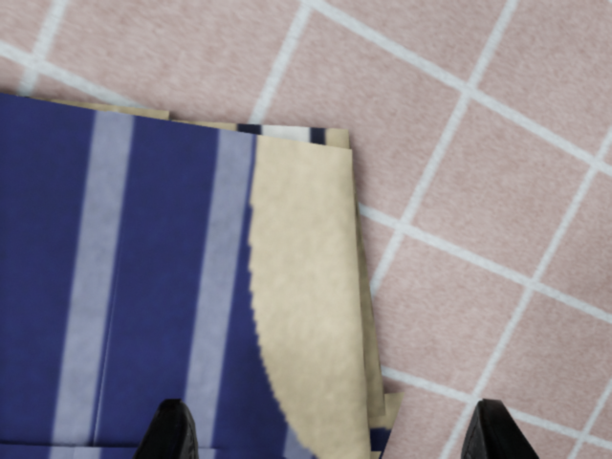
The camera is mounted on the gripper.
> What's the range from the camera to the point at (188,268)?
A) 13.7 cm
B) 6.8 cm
A) 13.7 cm
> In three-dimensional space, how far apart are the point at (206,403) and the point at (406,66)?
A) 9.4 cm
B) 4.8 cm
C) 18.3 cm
A) 9.4 cm
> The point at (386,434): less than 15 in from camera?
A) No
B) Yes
B) Yes
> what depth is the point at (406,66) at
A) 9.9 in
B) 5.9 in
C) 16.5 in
B) 5.9 in
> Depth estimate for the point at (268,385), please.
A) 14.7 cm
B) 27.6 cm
A) 14.7 cm
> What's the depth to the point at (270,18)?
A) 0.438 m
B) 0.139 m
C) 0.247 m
B) 0.139 m
